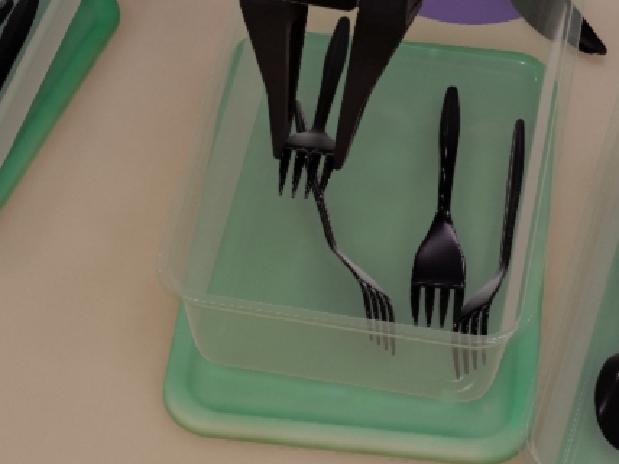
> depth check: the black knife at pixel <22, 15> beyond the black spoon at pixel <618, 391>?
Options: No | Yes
Yes
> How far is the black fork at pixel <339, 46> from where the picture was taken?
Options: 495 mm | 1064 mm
1064 mm
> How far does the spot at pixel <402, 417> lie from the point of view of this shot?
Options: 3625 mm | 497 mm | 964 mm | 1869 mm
964 mm
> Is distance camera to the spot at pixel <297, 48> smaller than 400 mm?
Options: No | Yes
No
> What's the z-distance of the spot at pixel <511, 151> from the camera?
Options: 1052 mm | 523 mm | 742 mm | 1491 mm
1052 mm
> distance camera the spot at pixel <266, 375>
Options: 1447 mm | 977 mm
977 mm
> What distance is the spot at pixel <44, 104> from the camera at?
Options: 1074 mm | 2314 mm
1074 mm
